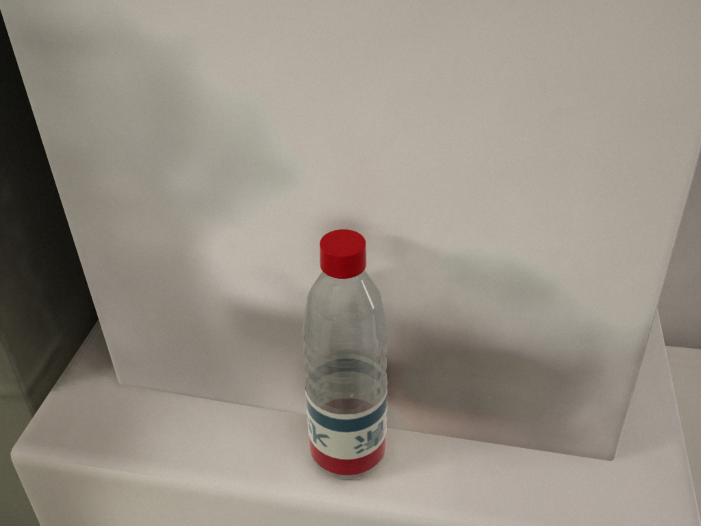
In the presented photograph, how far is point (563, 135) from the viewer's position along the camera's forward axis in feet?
1.556

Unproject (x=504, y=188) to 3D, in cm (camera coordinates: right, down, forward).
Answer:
(10.0, -4.9, 50.5)

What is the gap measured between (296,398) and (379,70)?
12.62 inches

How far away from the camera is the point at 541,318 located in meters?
0.566

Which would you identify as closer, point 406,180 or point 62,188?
point 406,180

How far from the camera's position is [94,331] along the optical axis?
0.781m

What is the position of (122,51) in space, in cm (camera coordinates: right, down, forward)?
(-14.7, -13.6, 49.9)

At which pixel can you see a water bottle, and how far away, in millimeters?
(346, 309), 525 millimeters

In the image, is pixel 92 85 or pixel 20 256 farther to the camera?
pixel 20 256

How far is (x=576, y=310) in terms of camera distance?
21.86 inches

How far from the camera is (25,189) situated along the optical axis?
67.6 centimetres

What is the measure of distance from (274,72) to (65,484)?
0.414m

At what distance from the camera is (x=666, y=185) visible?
18.95 inches

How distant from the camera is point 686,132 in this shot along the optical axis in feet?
1.502

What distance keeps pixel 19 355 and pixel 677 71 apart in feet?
1.886

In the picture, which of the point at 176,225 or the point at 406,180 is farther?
the point at 176,225

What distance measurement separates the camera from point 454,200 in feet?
1.700

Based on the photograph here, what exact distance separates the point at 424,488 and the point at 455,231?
0.738 ft
